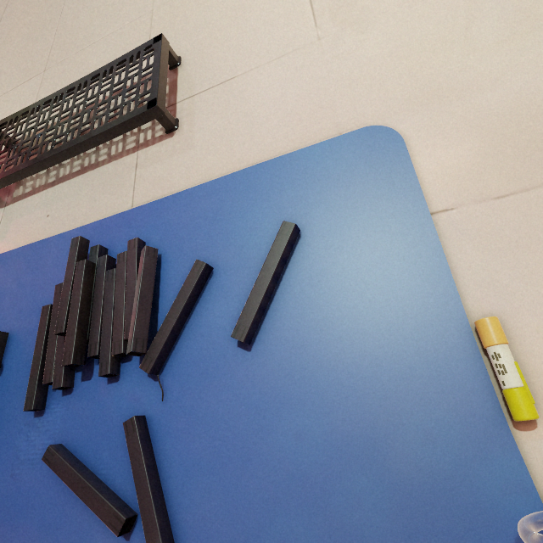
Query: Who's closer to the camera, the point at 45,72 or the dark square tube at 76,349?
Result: The dark square tube at 76,349 is the nearer one.
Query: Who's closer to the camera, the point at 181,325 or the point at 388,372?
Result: The point at 388,372 is the nearer one.
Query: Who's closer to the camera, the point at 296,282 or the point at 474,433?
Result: The point at 474,433 is the nearer one.
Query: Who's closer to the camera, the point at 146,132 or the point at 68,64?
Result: The point at 146,132 is the nearer one.
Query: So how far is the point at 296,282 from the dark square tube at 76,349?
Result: They're about 337 millimetres apart.
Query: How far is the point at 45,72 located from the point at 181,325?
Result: Just about 1010 millimetres.
